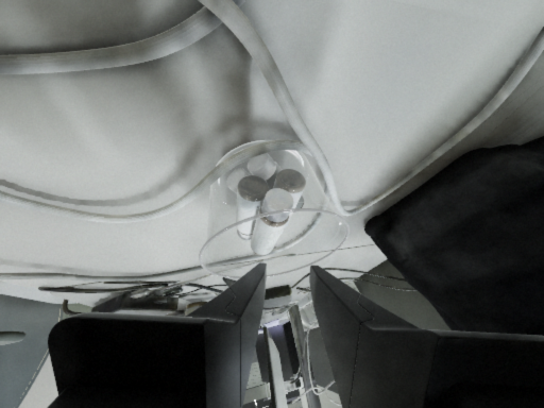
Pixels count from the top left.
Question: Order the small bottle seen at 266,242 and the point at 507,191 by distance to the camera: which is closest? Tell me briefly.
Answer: Looks like the small bottle seen at 266,242.

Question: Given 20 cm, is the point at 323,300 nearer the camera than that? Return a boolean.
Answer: true

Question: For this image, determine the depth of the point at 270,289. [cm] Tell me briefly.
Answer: Estimated at 54.5 cm.

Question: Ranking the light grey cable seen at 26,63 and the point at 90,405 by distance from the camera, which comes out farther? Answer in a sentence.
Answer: The light grey cable seen at 26,63 sits farther back.

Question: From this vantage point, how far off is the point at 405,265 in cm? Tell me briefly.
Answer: Somewhere near 25.0 cm.

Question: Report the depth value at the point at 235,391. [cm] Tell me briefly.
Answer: 5.2 cm, roughly.

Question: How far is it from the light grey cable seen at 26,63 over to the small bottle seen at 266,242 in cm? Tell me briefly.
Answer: About 16.5 cm, straight-line.

